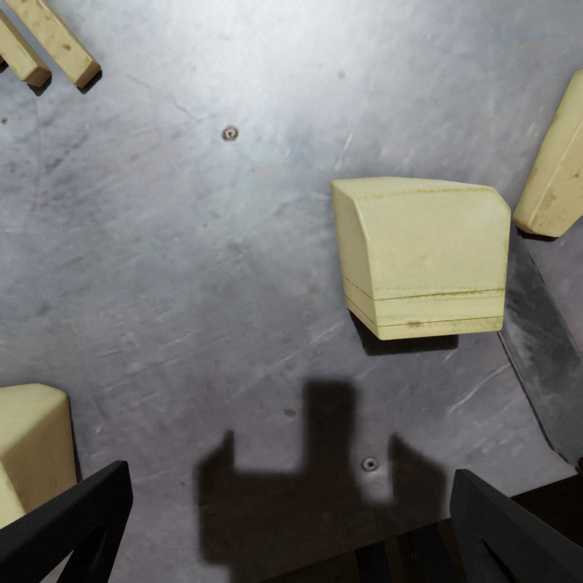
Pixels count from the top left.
Q: Is the pale yellow stick located at (37, 76) inside 10 cm of the manipulator's finger tips? Return a boolean.
A: false
Q: Is point (578, 404) inside 9.7 cm of the manipulator's finger tips? Return a boolean.
A: false
Q: Is point (546, 283) inside 34 cm of the manipulator's finger tips? Return a boolean.
A: true
Q: Is point (127, 537) inside 30 cm of the manipulator's finger tips? Return a boolean.
A: true
